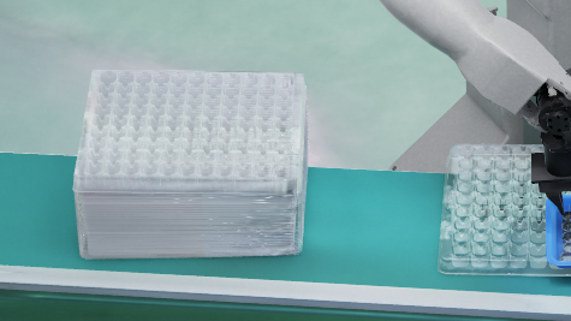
**What's nearer the camera in this picture, the surface at <447, 144> or the surface at <184, 301>?**
the surface at <184, 301>

**From where this photo was taken, how far away is the empty blister tray near <278, 188>?**
Roughly 3.71 metres.

**dist the surface at <22, 237> to the empty blister tray near <278, 188>?**
Roughly 0.47 metres.

**how far is it the surface at <3, 259> to the surface at <183, 299>**
My estimate is 0.32 metres.

**How far does the surface at <447, 144> sit from the surface at <561, 124>?**
Around 0.92 metres, point to point.

**Along the viewing direction, how far away is the surface at <561, 124>?**
Maybe 3.55 metres.

